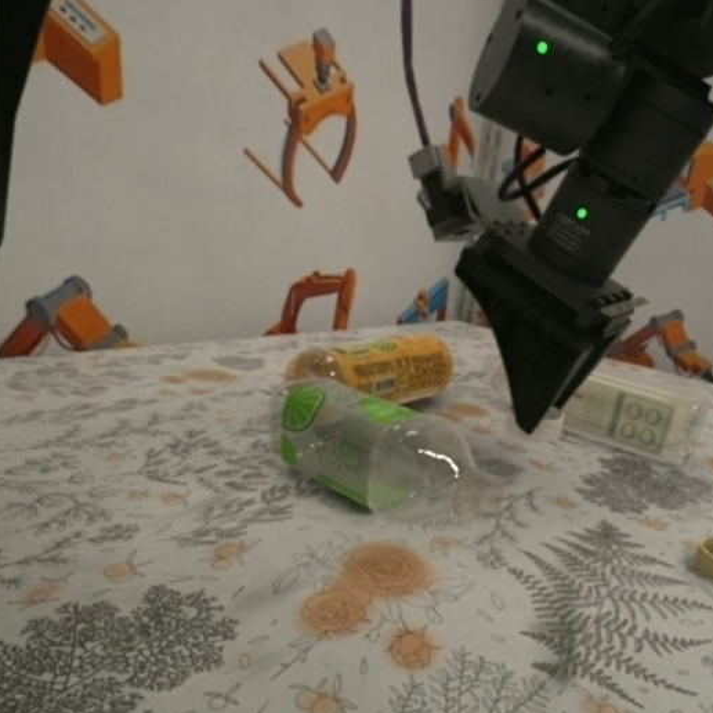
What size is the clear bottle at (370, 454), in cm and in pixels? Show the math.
Actual span ≈ 15.8 cm
Edges: (268, 418), (501, 500)
Span in the image = sqrt((501 - 268)^2 + (500 - 418)^2) = 247 px
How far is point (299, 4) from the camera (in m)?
0.67
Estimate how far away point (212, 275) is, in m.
0.69
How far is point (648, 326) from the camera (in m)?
0.95
